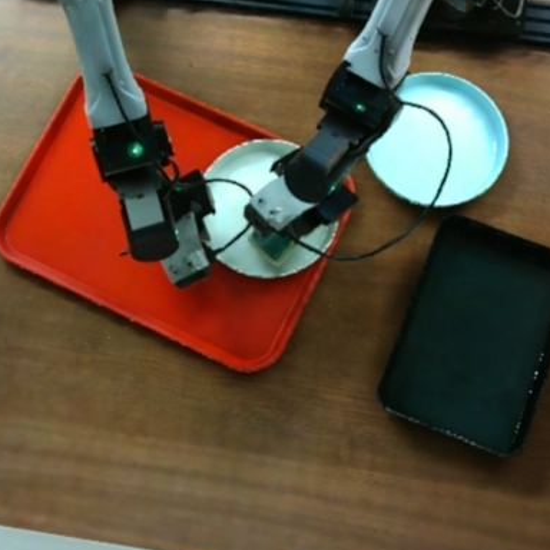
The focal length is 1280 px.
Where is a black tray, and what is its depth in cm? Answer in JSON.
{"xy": [463, 374], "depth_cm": 157.3}
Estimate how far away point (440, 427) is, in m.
1.554
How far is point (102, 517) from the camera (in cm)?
154.7
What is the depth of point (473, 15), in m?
1.686
